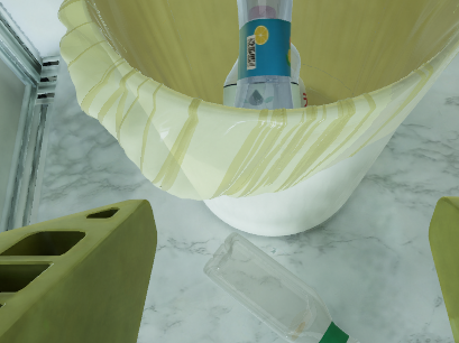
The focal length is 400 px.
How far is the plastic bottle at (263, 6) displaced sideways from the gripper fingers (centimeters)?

Left: 1.0 cm

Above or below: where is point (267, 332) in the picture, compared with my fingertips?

Below

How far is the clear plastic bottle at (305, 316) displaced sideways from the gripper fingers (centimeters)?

Right: 3.0 cm

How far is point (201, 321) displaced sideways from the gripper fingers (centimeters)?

Left: 8.1 cm

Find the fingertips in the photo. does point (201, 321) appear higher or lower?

Lower

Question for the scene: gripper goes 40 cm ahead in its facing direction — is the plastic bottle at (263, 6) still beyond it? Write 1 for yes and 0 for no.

0

